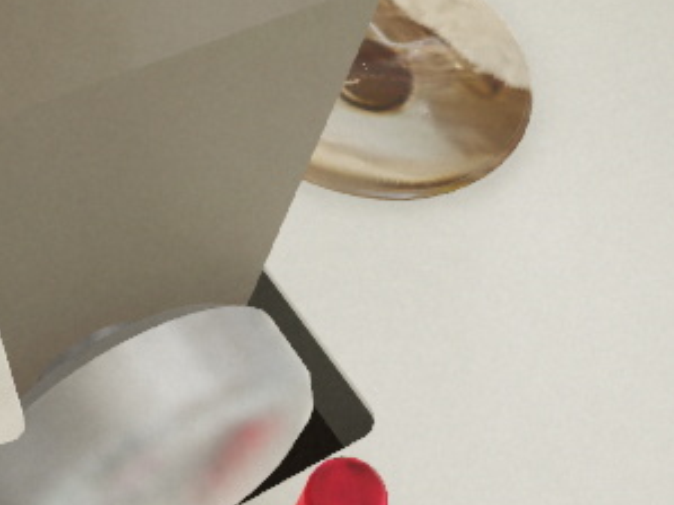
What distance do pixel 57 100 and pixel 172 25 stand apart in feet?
0.072

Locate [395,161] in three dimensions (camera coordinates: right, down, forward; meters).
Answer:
(0.015, -0.024, 0.301)

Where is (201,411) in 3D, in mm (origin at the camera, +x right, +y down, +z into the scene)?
(-20, 23, 159)

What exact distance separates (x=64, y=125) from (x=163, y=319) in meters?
0.032

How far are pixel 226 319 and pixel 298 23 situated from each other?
4.6 centimetres

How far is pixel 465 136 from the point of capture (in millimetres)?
311

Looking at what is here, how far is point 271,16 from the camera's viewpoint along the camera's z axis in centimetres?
16.8

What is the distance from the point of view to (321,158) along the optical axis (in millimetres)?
295

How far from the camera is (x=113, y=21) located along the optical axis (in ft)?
0.525

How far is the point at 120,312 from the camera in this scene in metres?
0.213

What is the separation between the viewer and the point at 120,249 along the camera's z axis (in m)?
0.193

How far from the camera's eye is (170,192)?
0.619 feet

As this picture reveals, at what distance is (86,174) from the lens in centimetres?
16.9

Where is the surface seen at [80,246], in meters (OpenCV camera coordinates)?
(-0.043, -0.001, 0.184)

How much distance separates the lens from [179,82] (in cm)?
16.5
